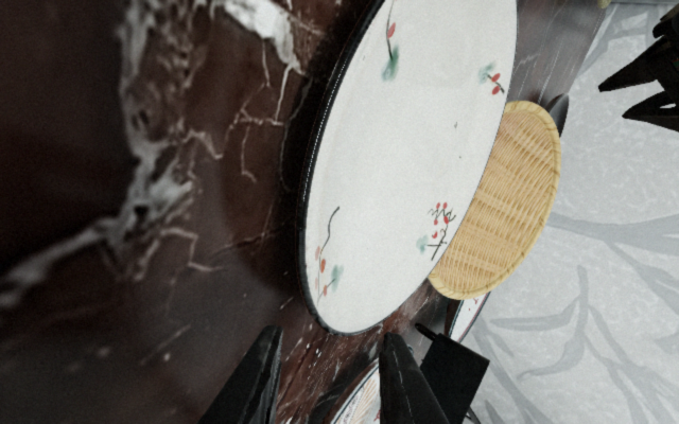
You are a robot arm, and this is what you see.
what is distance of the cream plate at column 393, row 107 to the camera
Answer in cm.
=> Approx. 15.6 centimetres.
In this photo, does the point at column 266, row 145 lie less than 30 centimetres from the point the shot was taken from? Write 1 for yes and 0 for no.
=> 1
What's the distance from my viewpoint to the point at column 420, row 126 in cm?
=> Approx. 18.3 centimetres.
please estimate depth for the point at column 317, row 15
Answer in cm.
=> Approx. 11.7 centimetres.
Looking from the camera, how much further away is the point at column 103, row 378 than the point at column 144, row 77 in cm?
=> Approx. 2.2 centimetres.
